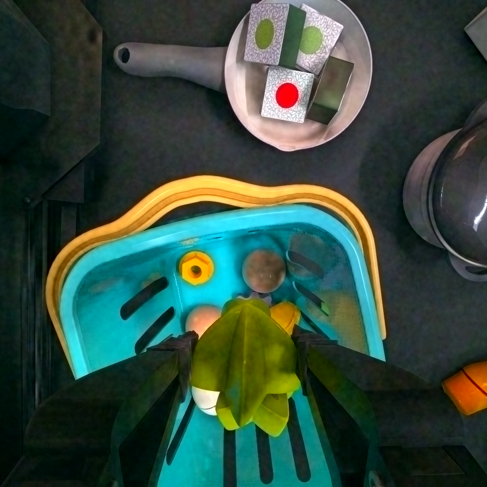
Horizontally, the yellow toy nut is offset from the gripper to the left.
Of the green white block at [282, 46] and the blue basket at [130, 243], the fingers are closer to the blue basket.
